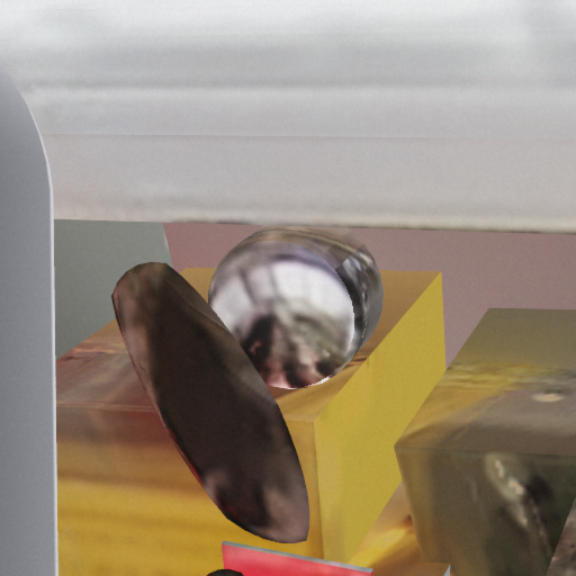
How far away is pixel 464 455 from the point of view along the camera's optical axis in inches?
10.72

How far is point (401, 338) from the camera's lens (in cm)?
31.7

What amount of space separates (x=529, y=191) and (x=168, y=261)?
20.1 cm

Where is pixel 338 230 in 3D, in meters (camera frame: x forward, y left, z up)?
(0.197, -0.007, 0.008)

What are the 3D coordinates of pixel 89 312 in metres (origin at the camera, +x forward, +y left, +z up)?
(0.331, 0.043, -0.005)

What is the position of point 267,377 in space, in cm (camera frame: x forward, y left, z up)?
(19.5, 0.3, -1.2)

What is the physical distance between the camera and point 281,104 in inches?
7.20

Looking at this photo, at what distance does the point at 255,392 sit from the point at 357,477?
0.12 meters

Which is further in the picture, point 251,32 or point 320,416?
point 320,416

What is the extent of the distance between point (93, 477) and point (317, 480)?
4.4 centimetres

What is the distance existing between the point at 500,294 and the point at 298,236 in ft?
0.62

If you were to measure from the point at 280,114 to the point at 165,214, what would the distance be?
0.84 inches

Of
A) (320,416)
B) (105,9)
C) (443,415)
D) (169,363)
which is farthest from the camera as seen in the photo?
(443,415)

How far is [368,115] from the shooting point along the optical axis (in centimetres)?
18.0

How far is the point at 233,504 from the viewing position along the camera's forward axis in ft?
0.57

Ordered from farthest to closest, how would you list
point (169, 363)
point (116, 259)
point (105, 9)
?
point (116, 259) > point (105, 9) > point (169, 363)

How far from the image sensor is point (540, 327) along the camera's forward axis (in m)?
0.34

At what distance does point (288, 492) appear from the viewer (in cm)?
17.2

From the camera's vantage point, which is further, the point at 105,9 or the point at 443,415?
the point at 443,415

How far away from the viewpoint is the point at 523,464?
0.27 metres

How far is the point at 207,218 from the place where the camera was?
0.629 ft

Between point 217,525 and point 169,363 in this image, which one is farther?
point 217,525

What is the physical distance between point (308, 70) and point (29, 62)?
38 mm
